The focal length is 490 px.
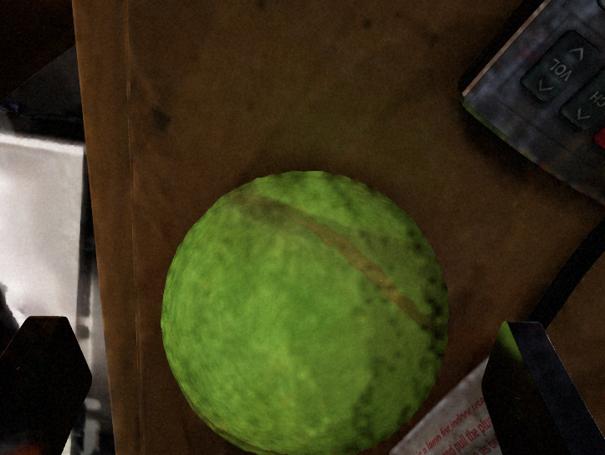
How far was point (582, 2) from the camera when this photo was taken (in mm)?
87

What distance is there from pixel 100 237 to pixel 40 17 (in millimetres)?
243

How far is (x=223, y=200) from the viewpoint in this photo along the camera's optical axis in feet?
0.328

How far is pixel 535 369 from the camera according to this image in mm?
82

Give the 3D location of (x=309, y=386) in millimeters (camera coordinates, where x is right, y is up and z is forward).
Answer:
(1, -26, 80)

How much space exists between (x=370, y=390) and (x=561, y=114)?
6.7 cm

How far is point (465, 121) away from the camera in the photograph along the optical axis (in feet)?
0.380

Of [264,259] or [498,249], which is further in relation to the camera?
[498,249]

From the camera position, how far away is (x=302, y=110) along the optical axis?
0.376 feet

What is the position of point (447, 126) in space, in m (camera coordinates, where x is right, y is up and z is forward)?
(0.035, 0.024, 0.117)

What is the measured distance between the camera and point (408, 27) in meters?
0.103

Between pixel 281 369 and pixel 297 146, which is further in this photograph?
pixel 297 146

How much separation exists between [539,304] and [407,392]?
0.244 ft

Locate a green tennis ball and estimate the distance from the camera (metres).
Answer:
(257, 321), 0.080 metres

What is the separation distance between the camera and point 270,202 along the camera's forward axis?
91 mm

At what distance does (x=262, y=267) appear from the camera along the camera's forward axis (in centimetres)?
8.2

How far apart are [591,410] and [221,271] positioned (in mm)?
167

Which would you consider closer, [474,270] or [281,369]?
[281,369]
